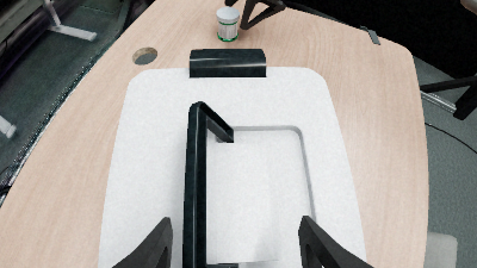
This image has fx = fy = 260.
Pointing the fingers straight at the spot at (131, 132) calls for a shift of 76 mm left and 13 mm up.
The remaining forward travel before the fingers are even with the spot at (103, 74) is 319 mm.
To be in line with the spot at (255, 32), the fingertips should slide 53 mm right.
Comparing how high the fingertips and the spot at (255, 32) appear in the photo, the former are lower.
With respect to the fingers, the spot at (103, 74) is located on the left.
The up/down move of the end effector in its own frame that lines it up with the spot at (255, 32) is 41 mm up.
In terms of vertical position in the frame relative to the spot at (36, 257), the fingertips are further up.
